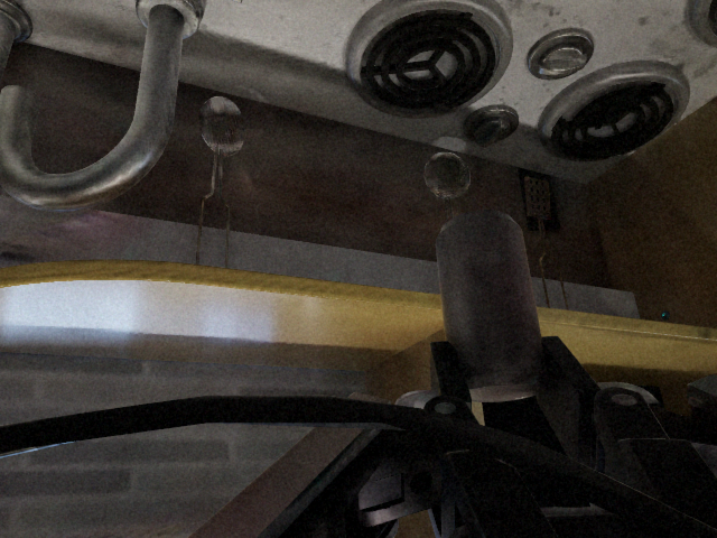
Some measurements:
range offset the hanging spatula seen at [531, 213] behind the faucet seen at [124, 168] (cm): 22.7
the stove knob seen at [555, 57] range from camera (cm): 43.6
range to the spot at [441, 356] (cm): 15.0
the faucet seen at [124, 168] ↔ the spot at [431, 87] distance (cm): 27.6
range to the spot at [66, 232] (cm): 35.1
